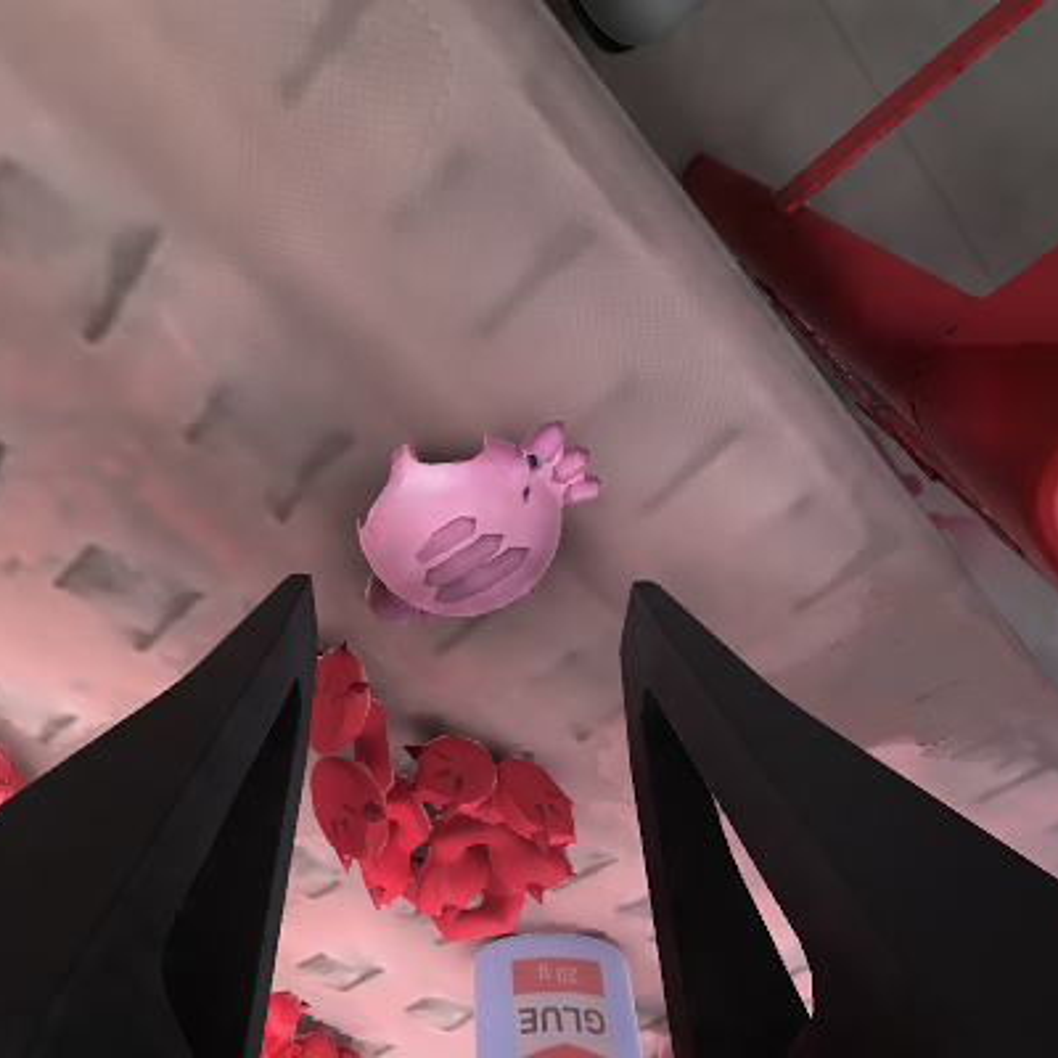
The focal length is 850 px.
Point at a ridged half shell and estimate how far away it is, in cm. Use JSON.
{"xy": [509, 517], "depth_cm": 10.9}
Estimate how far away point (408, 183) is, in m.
0.094
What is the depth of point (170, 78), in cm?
8.8
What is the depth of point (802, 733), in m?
0.077
